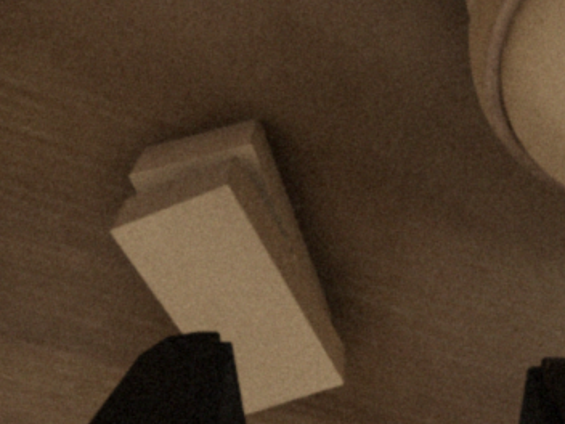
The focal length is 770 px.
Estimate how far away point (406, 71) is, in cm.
17.6
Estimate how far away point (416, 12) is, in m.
0.168
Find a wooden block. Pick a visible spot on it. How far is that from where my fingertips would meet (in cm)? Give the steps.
Where the fingertips would meet: at (381, 388), depth ≈ 10.8 cm
Wooden block: at (174, 227), depth ≈ 16.6 cm
Forward = object depth − fingertip depth = 16.6 − 10.8 = 5.8 cm
Right of the fingertips ≈ -4.4 cm
Down from the fingertips ≈ -2.9 cm
Total distance = √(forward² + right² + down²) = √(5.8² + (-4.4)² + (-2.9)²) = 7.8 cm
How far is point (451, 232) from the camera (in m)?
0.201
